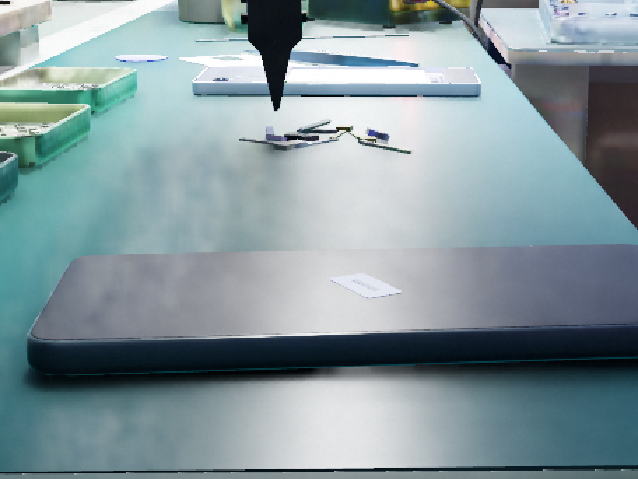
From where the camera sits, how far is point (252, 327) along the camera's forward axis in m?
0.295

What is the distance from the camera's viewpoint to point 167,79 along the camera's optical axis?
2.635ft

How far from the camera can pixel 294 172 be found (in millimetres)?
515

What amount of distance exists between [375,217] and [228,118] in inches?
9.01

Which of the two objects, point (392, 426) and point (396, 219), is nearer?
point (392, 426)

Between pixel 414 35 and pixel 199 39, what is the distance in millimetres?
189

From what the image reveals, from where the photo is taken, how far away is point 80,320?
302 millimetres

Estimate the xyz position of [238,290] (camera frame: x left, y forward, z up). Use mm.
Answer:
(20, 324, -13)

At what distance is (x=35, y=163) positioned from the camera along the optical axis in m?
0.527

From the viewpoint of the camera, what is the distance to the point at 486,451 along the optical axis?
0.249 m

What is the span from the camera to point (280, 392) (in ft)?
0.924

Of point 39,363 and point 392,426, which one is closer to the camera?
point 392,426

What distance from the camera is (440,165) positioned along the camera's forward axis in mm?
528

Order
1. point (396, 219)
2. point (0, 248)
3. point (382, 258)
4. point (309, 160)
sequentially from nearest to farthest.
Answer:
point (382, 258), point (0, 248), point (396, 219), point (309, 160)

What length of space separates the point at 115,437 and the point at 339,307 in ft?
0.233

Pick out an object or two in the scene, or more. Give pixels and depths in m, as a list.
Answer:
- black rectangular slab (158, 335): 0.291 m

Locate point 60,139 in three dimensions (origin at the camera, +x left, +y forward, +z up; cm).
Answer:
(11.1, 55.5, 4.3)

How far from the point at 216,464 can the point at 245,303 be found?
72mm
